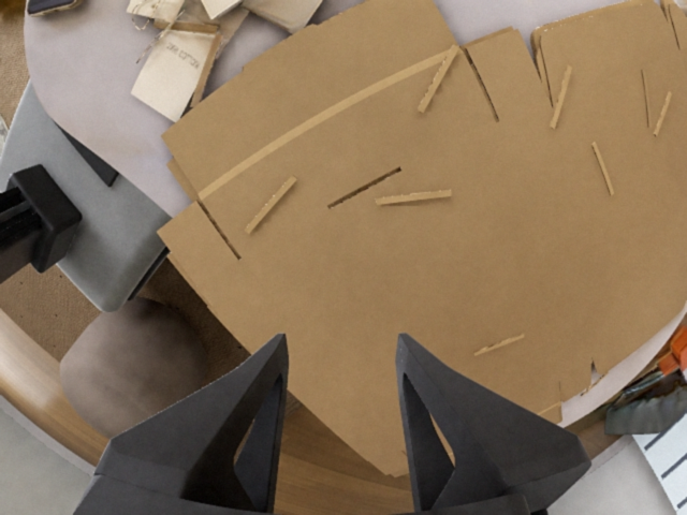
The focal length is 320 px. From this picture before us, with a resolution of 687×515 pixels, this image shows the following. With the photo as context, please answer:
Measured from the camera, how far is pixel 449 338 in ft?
0.85

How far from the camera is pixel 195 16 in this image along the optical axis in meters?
0.16

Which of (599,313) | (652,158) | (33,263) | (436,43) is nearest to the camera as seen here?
(436,43)

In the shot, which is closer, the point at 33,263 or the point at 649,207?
the point at 649,207

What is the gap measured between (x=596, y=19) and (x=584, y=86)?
61mm

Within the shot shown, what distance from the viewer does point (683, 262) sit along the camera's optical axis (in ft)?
0.76

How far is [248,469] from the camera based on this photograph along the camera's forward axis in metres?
0.08

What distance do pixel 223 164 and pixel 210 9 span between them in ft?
0.35

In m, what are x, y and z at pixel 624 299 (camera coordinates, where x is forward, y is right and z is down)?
(0.250, 0.299, 0.045)

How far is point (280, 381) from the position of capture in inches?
3.99

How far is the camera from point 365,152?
19.4 cm

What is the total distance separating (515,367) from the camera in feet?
0.92

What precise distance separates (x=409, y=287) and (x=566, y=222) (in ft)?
0.46

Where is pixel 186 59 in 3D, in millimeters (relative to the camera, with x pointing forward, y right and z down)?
(169, -105, -132)

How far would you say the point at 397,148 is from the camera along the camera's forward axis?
19.3 cm

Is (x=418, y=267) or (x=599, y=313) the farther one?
(x=599, y=313)

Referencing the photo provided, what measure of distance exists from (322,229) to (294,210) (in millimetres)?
22
